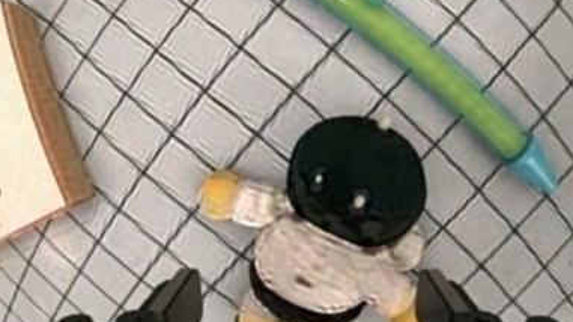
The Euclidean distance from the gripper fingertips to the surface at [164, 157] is 16.9 centimeters.
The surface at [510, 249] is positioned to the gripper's right.
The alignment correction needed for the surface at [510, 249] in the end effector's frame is 15.9 centimeters right and 3.2 centimeters down.
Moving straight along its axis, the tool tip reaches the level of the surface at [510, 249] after 12.2 centimeters.
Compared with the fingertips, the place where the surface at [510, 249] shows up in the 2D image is higher.
